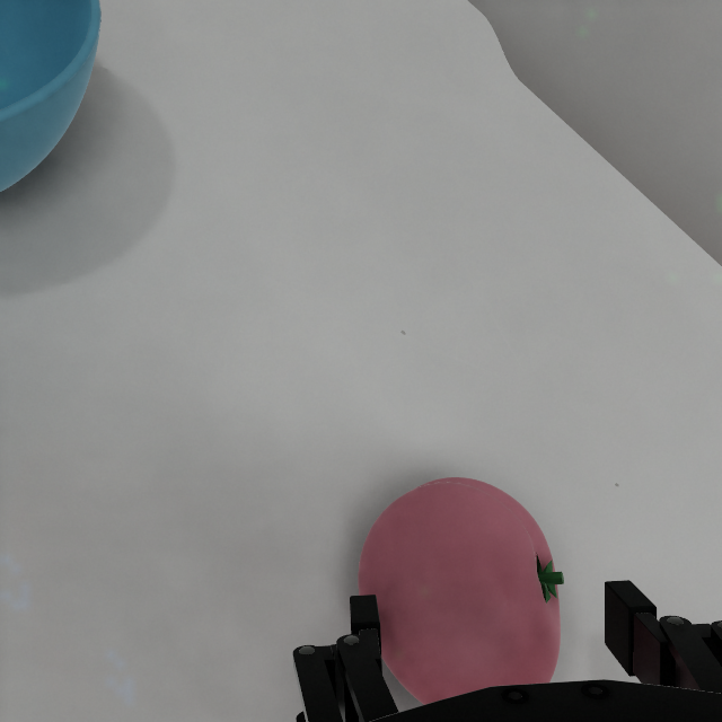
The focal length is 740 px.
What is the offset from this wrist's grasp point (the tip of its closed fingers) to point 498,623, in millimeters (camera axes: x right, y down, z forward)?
(3, 4, 9)

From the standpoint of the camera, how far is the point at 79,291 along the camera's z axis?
277mm

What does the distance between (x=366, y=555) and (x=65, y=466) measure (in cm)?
10.1

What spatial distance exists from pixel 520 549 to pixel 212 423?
113 mm

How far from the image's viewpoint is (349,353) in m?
0.292

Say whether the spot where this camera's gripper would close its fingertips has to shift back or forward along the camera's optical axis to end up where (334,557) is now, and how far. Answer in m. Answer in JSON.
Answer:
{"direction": "forward", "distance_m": 0.050}

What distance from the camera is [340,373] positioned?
0.285 m

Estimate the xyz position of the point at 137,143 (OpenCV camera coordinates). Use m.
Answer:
(-0.099, -0.096, 0.328)

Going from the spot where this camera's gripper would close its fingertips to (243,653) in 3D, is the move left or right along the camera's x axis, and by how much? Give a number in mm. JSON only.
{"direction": "left", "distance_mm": 69}

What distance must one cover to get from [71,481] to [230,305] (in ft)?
0.298

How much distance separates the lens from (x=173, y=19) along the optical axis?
0.384 metres

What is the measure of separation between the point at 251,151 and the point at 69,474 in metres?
0.174

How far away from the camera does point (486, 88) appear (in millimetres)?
418

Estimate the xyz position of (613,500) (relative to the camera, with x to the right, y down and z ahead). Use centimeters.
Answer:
(9.6, 5.3, 28.3)

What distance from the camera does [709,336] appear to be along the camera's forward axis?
34.8 cm

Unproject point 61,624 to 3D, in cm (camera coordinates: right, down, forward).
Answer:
(-8.6, 7.6, 21.3)

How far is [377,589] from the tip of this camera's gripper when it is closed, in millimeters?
35

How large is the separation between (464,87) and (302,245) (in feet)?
0.534

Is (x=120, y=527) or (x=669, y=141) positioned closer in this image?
(x=120, y=527)

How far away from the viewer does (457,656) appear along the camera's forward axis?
0.199 meters

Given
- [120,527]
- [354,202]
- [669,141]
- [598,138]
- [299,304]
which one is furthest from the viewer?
[598,138]

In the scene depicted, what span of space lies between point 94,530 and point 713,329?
0.285 m

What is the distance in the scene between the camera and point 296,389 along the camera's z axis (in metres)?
0.276

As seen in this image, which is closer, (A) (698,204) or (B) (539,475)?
(B) (539,475)

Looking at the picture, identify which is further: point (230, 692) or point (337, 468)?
point (337, 468)

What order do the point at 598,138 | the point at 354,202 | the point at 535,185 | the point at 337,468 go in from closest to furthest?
the point at 337,468
the point at 354,202
the point at 535,185
the point at 598,138

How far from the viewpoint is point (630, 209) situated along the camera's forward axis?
38.8 centimetres
